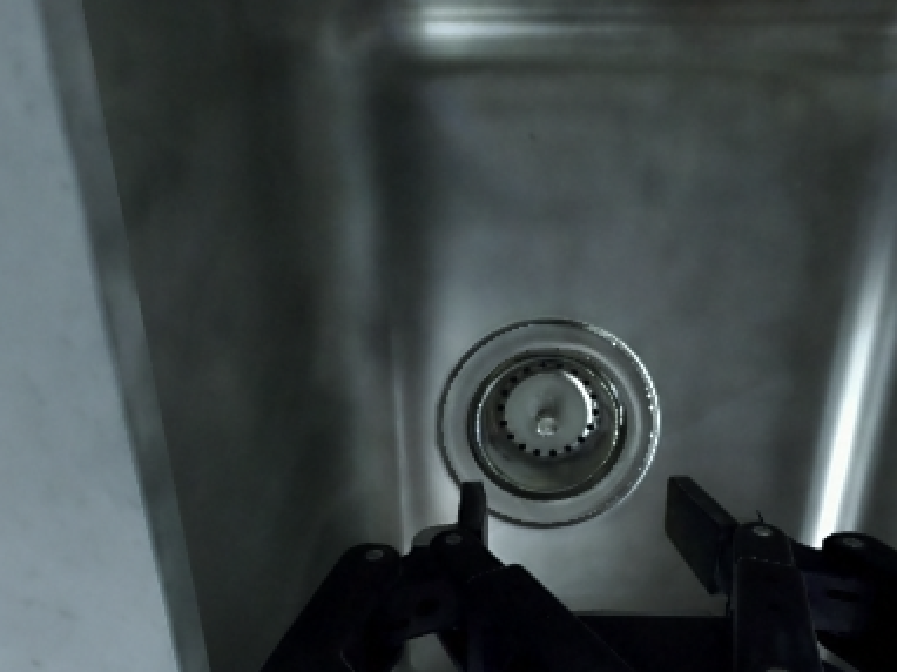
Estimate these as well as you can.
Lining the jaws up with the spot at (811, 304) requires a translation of one hundred thirty-two millimetres right and sixty-one millimetres up.
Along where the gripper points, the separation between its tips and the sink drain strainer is one hundred twenty-two millimetres.
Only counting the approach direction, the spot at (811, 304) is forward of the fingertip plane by eighty-five millimetres.
